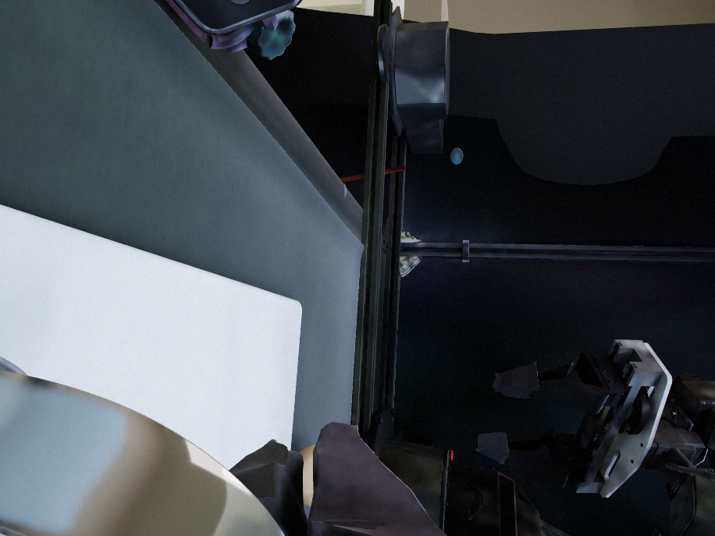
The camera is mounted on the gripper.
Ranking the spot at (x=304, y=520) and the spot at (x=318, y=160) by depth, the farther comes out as the spot at (x=318, y=160).
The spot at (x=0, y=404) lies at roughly 1.8 inches from the camera.
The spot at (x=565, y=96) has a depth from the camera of 33.1 inches.
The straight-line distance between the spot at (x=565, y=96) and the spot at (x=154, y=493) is 36.3 inches.
